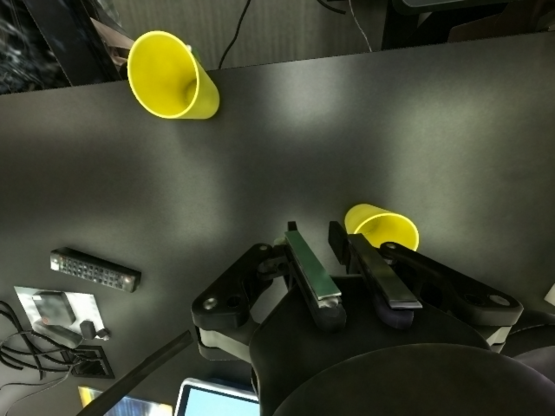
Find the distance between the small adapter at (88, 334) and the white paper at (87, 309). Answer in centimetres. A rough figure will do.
6 centimeters or so.
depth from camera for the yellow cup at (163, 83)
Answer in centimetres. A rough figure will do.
23 centimeters from the camera.
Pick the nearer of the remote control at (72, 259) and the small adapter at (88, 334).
The remote control is in front.
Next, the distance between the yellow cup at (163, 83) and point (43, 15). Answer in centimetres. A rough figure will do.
Estimated: 29 centimeters.
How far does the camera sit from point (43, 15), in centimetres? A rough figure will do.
Close to 30 centimeters.
